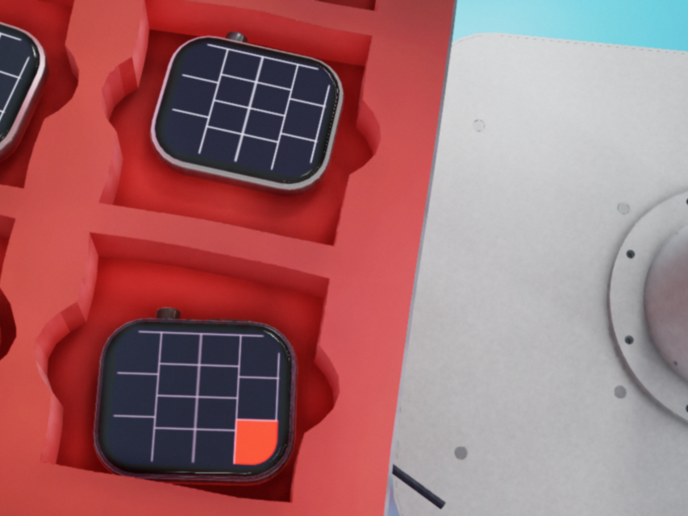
**The surface at (199, 78) or the red trays near (402, 475), farther from camera?**
the red trays near (402, 475)

**Guess how far the surface at (253, 35) is from the lens. In cm, please.**
32.3 centimeters

**What is the depth value of the surface at (210, 83)? In cm, please.**
30.8 centimeters

**Does the surface at (237, 169) or the surface at (512, 504) sit farther from the camera?**
the surface at (512, 504)

